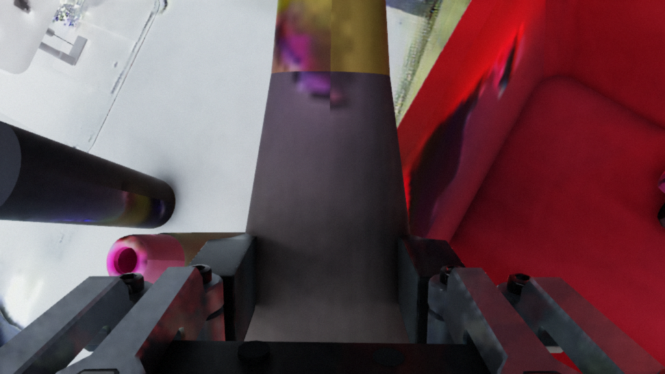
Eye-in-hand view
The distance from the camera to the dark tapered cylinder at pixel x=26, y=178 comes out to 284 millimetres.
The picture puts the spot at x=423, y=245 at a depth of 127 millimetres.
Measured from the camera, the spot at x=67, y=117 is 487 millimetres away.
